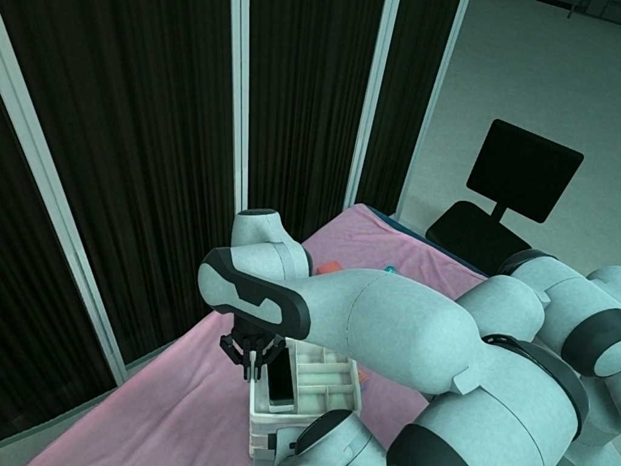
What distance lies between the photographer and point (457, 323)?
0.414 meters

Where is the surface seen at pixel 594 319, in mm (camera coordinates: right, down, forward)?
(365, 111, 570)

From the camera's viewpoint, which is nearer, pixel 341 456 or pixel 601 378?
pixel 341 456

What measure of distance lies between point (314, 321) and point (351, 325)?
0.177 ft

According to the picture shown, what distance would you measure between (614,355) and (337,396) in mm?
504

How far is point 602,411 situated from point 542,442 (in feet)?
2.081

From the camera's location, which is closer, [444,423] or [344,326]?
[444,423]

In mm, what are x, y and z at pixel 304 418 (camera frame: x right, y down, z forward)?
(-11, 352, 841)

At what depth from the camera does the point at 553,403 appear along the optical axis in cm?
40.4

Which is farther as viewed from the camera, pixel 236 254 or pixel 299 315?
pixel 236 254

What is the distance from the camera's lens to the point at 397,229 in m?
1.578

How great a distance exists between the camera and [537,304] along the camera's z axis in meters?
0.589

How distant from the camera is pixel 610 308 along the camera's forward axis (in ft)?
1.910

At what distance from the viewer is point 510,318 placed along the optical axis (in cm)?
57.9

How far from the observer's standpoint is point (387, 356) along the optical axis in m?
0.431

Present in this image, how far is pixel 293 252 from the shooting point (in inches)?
27.32

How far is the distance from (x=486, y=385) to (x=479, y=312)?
0.645 feet
